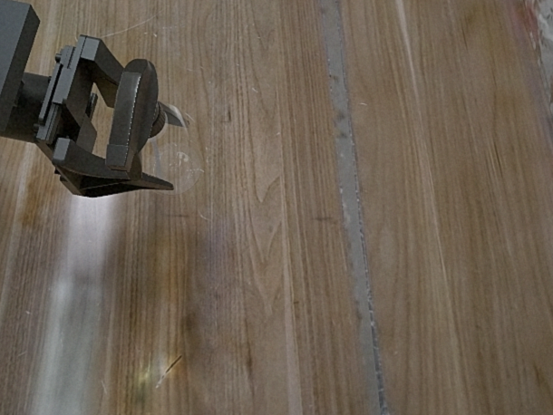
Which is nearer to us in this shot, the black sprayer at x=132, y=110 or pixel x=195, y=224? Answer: The black sprayer at x=132, y=110.
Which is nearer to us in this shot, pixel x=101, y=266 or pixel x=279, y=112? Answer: Pixel x=101, y=266.
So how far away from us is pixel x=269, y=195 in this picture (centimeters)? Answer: 77.7 cm.
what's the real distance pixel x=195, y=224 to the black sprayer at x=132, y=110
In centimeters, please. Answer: 27.5 cm.
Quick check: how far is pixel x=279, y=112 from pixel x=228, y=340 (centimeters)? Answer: 28.4 cm.
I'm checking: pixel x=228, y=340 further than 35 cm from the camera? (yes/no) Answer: Yes.
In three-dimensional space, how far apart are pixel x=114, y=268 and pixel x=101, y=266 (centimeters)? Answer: 1.4 cm.
